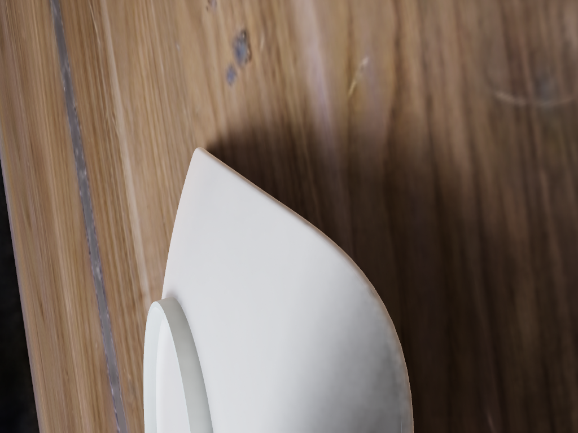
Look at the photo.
Report the depth value at point x=428, y=32.
Answer: 16.0 centimeters
Straight-line distance, point x=528, y=117 to point x=106, y=430?
Answer: 38.3 centimeters
Say which is more distant from the camera: point x=528, y=117 or point x=389, y=361.
Answer: Point x=528, y=117
Which of these is closer to the viewer: point x=106, y=430 or point x=153, y=235?
Answer: Point x=153, y=235
